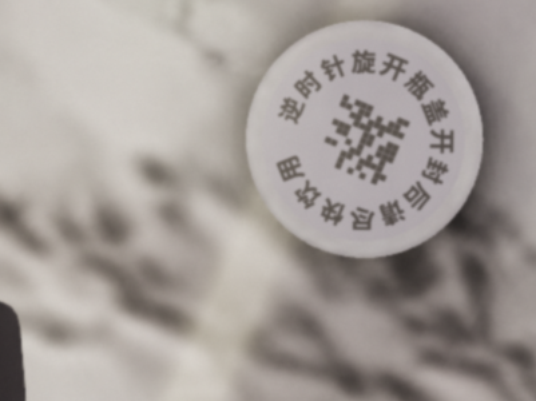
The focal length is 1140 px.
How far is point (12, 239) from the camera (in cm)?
15.6
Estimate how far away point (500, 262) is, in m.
0.151
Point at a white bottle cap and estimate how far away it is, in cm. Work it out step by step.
Position in the image: (326, 163)
Endpoints: (246, 139), (482, 139)
Size in pixels = 482 - 246 = 236 px
Physical size ≈ 2.9 cm
Distance = focal length × physical size / size in pixels = 1140 × 2.9 / 236 = 14.0 cm
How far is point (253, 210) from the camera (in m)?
0.153
